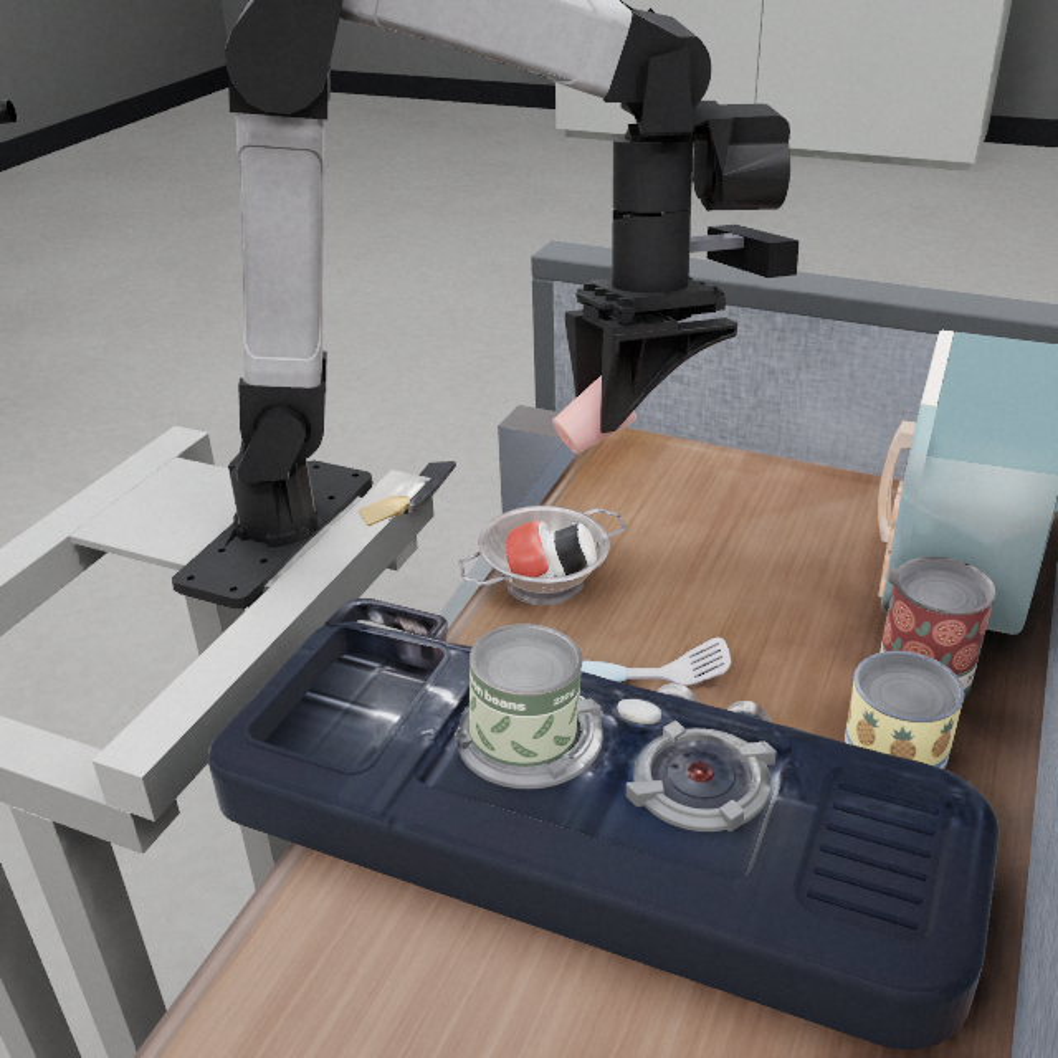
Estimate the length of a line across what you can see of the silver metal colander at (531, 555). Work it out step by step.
Real size ≈ 10.1 cm
Edges: (469, 555), (606, 555)
Apparent size = 606 - 469 = 137 px
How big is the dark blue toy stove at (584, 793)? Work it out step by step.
Real size ≈ 43.8 cm
Edges: (266, 683), (986, 932)
Apparent size = √((986 - 266)² + (932 - 683)²) = 762 px
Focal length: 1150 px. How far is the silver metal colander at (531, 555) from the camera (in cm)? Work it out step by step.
Distance = focal length × real size / apparent size = 1150 × 10.1 / 137 = 84.8 cm
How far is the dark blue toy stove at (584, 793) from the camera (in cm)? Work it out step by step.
Distance = focal length × real size / apparent size = 1150 × 43.8 / 762 = 66.1 cm
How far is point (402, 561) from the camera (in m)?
1.040
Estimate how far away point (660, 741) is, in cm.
66.6
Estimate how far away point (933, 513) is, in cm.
75.6
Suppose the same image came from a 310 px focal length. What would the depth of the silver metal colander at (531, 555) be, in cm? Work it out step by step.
Distance = focal length × real size / apparent size = 310 × 10.1 / 137 = 22.9 cm
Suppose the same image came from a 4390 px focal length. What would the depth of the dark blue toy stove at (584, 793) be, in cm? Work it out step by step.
Distance = focal length × real size / apparent size = 4390 × 43.8 / 762 = 252.3 cm
